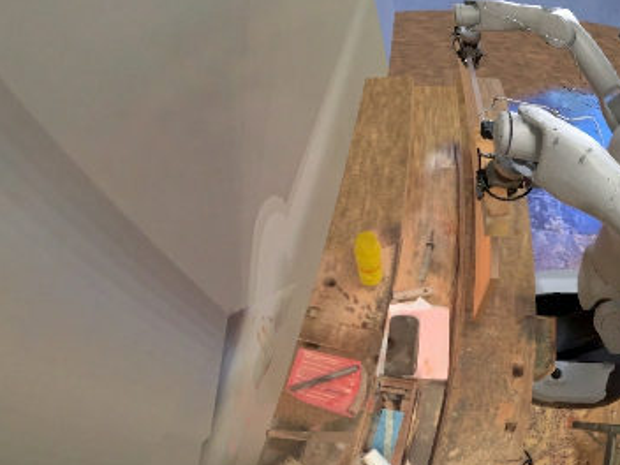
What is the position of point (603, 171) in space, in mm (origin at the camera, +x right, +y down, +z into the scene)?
(397, -85, 365)

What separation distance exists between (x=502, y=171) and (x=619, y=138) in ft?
1.27

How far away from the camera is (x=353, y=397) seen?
717mm

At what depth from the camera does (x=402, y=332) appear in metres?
0.93

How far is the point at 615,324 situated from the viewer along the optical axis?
841 mm

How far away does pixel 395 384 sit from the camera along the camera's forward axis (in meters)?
0.86

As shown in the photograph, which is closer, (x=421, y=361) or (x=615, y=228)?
(x=615, y=228)

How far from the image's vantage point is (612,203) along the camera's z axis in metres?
0.35

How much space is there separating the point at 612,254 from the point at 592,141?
1.754 ft

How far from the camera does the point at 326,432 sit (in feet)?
2.62

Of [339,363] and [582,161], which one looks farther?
[339,363]

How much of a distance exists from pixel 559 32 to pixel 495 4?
218 millimetres

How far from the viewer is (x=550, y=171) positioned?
0.45 meters

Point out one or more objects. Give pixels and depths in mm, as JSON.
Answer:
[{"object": "wooden tray", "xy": [393, 393], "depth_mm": 847}, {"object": "yellow bottle", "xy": [370, 275], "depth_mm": 962}, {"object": "dark rounded slab", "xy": [409, 333], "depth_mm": 917}]

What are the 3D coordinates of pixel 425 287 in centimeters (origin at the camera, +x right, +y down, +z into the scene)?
(33.8, 15.7, 99.7)

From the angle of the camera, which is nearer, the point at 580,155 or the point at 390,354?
the point at 580,155

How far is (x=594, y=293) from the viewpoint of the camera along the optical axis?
81.5 centimetres

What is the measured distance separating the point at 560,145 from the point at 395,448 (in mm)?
752
